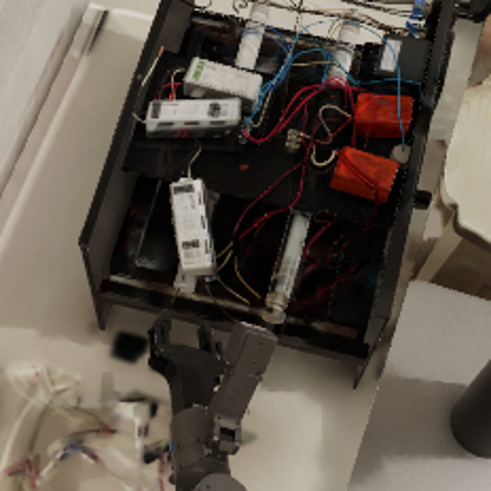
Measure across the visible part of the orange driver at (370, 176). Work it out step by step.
True size: about 6.7 cm
Edges: (336, 166), (393, 184)
Size in the image = sqrt((393 - 336)^2 + (184 - 166)^2) = 60 px
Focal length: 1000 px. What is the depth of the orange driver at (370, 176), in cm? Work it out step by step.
Depth = focal length * true size / size in the image = 1000 * 6.7 / 60 = 111.7 cm
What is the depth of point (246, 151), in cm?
119.6
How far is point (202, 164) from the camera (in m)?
1.191
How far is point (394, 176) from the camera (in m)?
1.141
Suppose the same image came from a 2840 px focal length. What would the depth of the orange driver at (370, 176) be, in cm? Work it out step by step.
Depth = focal length * true size / size in the image = 2840 * 6.7 / 60 = 317.1 cm
